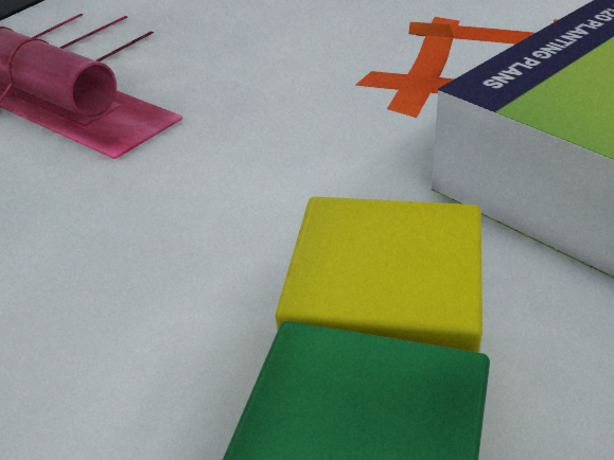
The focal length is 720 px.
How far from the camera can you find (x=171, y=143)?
33.4 cm

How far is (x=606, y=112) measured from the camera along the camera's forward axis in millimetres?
244

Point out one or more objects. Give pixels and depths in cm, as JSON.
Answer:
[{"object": "orange-red lattice", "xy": [426, 73], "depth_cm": 37.1}, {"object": "pinkish-red tube", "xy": [47, 71], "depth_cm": 34.5}]

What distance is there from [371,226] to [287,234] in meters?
0.083

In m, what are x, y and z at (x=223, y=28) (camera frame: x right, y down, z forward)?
(-0.051, -0.122, 0.434)

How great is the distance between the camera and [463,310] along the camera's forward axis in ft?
0.560

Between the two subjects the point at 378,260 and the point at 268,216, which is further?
the point at 268,216

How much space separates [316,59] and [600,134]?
193 millimetres

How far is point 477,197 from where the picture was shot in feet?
0.900

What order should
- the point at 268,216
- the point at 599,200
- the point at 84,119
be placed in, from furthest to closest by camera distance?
1. the point at 84,119
2. the point at 268,216
3. the point at 599,200

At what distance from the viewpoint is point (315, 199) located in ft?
0.685

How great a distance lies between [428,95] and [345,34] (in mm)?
87

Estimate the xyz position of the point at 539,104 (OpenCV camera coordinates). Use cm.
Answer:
(8.2, -4.4, 25.0)

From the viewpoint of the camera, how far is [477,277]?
17.9cm

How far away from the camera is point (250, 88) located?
371mm

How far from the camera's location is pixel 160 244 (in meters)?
0.277

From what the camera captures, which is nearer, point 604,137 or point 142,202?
point 604,137

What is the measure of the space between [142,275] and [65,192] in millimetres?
70
